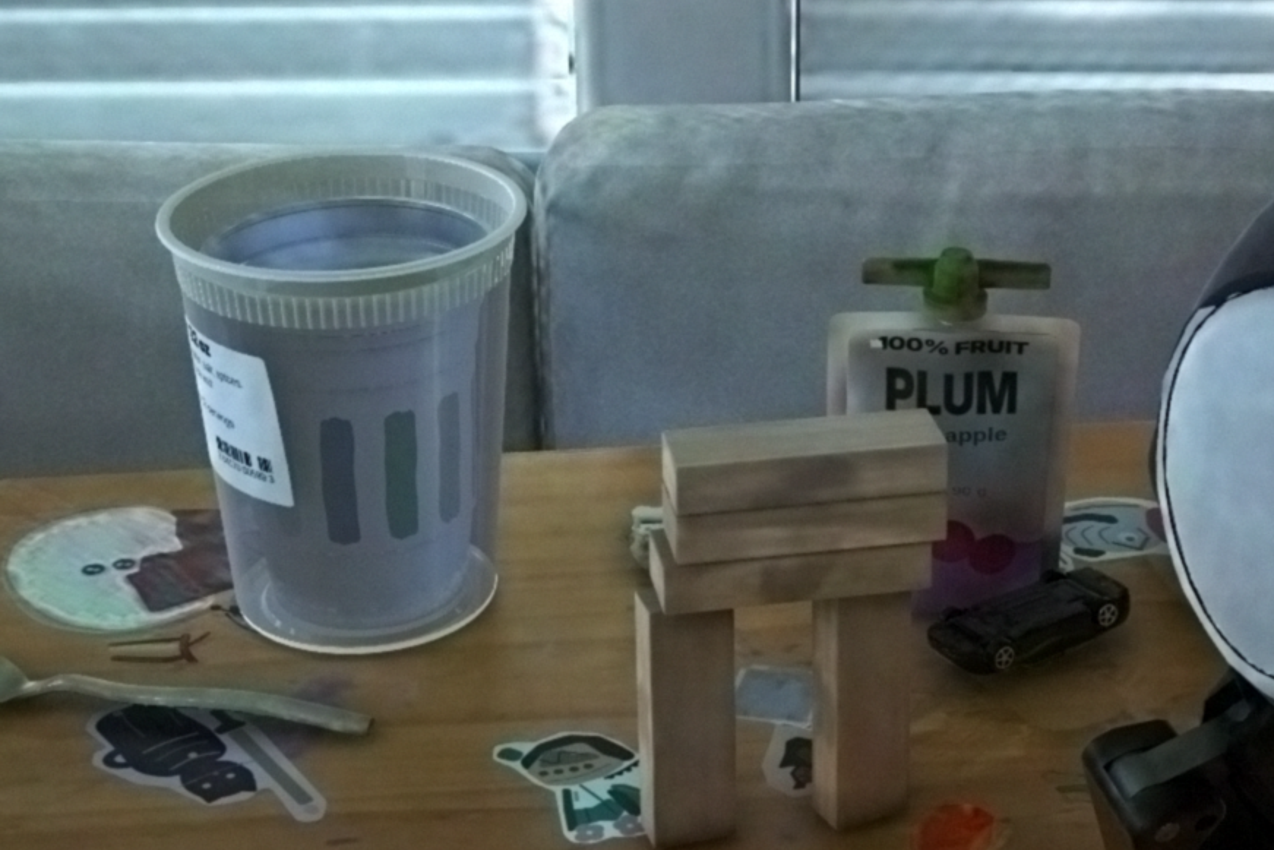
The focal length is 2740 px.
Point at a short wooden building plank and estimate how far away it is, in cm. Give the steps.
Location: (713, 542)
Edges: (662, 522), (946, 532)
Span in the image = √((946 - 662)² + (532 - 522)²) = 284 px
True span ≈ 7.8 cm
Depth = focal length · true span / span in the image = 2740 · 7.8 / 284 = 75.3 cm
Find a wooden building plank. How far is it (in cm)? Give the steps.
Location: (892, 464)
Edges: (662, 473), (947, 447)
Span in the image = √((947 - 662)² + (473 - 447)²) = 286 px
True span ≈ 7.8 cm
Depth = focal length · true span / span in the image = 2740 · 7.8 / 286 = 74.7 cm
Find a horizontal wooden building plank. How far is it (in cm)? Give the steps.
Location: (897, 566)
Edges: (649, 572), (931, 572)
Span in the image = 931 - 649 = 282 px
True span ≈ 7.8 cm
Depth = focal length · true span / span in the image = 2740 · 7.8 / 282 = 75.8 cm
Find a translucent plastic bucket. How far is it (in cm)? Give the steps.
Location: (405, 436)
Edges: (326, 149), (433, 639)
Span in the image = √((433 - 326)² + (639 - 149)²) = 502 px
True span ≈ 16.9 cm
Depth = focal length · true span / span in the image = 2740 · 16.9 / 502 = 92.2 cm
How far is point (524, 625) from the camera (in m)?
0.90
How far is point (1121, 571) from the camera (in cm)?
93.5
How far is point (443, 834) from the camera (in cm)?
78.7
